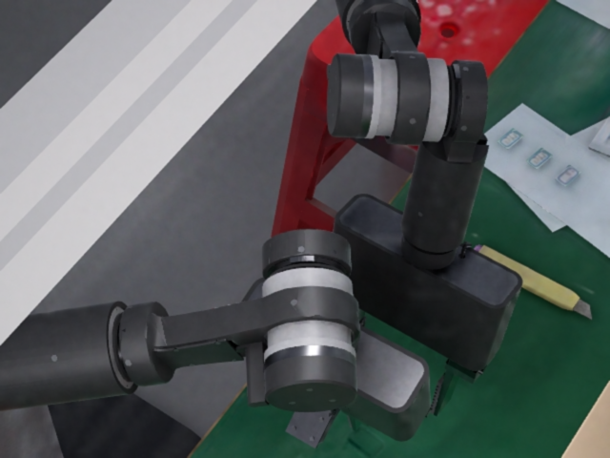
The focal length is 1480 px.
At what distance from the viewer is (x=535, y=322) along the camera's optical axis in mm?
1337

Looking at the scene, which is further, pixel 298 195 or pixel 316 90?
pixel 298 195

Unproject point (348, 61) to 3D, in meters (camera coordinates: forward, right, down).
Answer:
(0.976, 0.029, -0.111)

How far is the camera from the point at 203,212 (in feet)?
7.835

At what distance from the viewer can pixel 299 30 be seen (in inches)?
103.29

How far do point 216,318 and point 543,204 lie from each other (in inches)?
22.83

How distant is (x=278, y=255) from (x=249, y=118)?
161.0 centimetres

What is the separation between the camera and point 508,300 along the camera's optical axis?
3.531 feet

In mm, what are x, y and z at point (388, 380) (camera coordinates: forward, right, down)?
(1041, 59, 106)

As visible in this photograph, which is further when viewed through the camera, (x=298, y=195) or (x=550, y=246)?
(x=298, y=195)

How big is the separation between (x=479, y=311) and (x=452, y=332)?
39 millimetres

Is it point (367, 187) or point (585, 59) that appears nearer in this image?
point (585, 59)

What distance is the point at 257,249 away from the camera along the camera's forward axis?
2.343 metres

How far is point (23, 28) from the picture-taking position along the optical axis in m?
2.634

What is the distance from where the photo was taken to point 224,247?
7.698ft

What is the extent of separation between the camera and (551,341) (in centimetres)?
132.5

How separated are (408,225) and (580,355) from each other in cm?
32.0
